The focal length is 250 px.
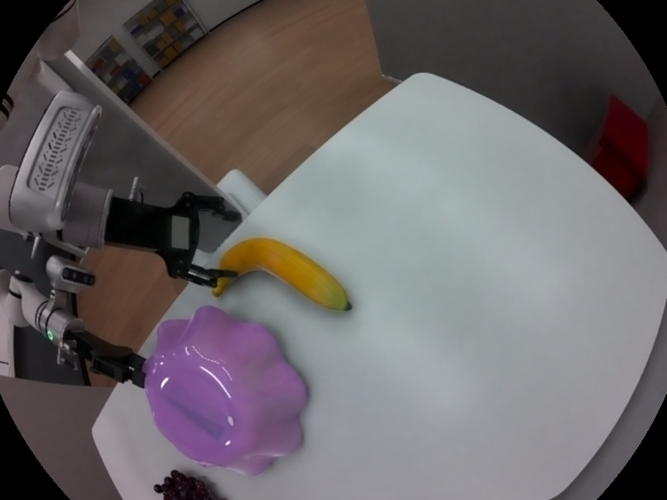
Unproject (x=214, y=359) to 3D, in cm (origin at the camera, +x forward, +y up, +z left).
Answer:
(20.3, -10.4, 11.3)

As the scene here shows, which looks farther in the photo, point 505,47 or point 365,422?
point 505,47

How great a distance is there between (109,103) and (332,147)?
0.513 metres

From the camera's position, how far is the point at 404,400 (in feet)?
0.720

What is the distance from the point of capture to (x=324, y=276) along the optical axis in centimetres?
25.6

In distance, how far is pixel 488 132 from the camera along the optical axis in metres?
0.295

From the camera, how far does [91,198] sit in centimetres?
13.7

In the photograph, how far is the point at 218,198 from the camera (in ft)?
0.850

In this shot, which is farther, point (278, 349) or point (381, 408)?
point (278, 349)

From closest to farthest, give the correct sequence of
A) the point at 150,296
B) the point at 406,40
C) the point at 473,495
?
the point at 473,495
the point at 406,40
the point at 150,296

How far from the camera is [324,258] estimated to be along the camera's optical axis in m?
0.299

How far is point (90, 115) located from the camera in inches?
3.54

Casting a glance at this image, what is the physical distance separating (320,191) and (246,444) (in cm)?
31.5

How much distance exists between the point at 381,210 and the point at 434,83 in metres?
0.286

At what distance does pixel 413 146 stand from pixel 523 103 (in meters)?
1.070

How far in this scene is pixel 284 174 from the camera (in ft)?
4.474

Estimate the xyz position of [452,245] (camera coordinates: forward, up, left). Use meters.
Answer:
(0.261, 0.005, -0.134)
